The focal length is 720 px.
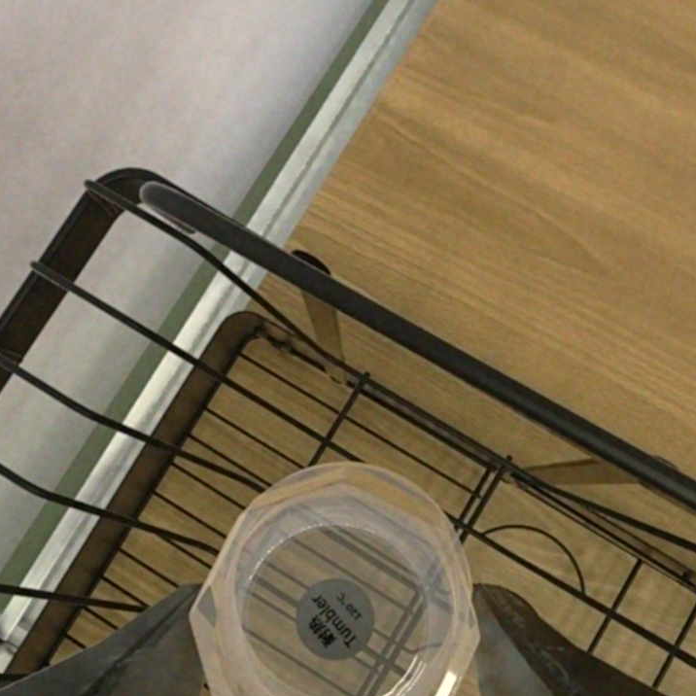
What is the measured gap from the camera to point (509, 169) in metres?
0.436

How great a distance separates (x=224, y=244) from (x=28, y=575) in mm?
353

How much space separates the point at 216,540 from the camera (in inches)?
15.87

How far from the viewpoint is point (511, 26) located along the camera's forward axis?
45.2cm

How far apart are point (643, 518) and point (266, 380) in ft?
0.738

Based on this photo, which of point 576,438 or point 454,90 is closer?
point 576,438

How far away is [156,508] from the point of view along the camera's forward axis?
1.337ft

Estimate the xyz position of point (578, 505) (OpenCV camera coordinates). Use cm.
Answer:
(10.7, 7.4, 33.4)

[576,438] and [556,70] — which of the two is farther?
[556,70]

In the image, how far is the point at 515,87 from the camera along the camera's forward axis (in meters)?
0.445

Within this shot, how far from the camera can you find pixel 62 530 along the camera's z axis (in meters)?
0.423

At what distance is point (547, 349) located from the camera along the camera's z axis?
41.6 centimetres

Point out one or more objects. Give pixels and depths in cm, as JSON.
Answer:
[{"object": "clear cup", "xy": [358, 560], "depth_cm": 12.5}]

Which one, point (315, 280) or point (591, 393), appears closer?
point (315, 280)

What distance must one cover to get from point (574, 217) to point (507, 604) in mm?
344

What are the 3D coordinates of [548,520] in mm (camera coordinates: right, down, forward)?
(112, 96, 399)

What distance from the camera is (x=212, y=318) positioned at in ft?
1.473

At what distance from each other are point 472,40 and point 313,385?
23.0 cm
